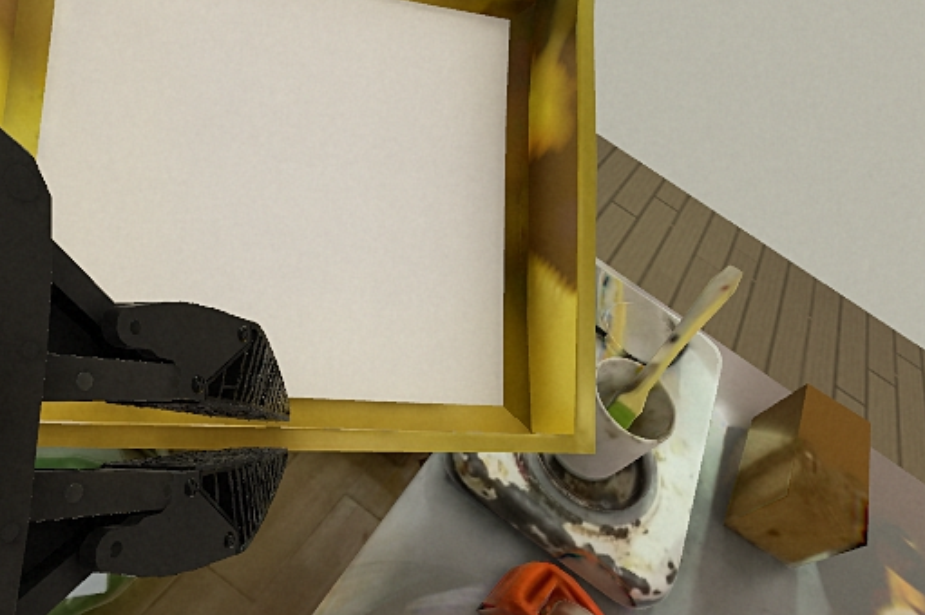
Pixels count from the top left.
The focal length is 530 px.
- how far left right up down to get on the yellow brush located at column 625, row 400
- right 17.9 cm, then up 2.8 cm
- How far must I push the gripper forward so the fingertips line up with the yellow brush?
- about 27.1 cm
